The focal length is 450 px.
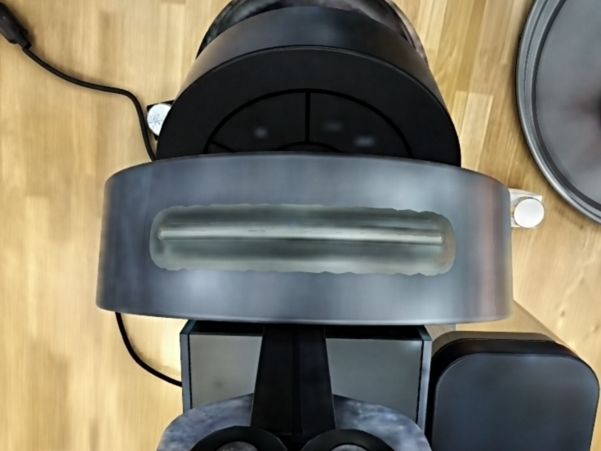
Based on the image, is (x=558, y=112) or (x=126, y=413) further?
(x=126, y=413)

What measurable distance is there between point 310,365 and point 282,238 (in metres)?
0.021

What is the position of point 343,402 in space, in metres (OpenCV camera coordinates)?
(0.007, 0.027, 0.068)

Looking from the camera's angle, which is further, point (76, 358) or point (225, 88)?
point (76, 358)

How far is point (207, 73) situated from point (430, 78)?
0.237ft

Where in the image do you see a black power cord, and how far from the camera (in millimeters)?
[2,20], 459 millimeters

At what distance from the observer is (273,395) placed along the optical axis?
0.063 meters

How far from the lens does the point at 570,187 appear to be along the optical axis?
488 mm

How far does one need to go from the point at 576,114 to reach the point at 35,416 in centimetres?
74.2

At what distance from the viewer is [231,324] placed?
234mm

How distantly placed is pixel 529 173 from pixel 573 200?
54 millimetres

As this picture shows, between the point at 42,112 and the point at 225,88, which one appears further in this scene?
the point at 42,112

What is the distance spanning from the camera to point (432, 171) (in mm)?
91

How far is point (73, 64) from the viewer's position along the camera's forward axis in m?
0.483

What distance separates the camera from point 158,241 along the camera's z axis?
0.090 metres

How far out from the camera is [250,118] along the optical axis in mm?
142

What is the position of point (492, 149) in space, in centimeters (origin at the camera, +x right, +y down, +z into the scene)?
(21.1, -8.4, 48.9)

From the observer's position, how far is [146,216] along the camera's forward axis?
95 mm
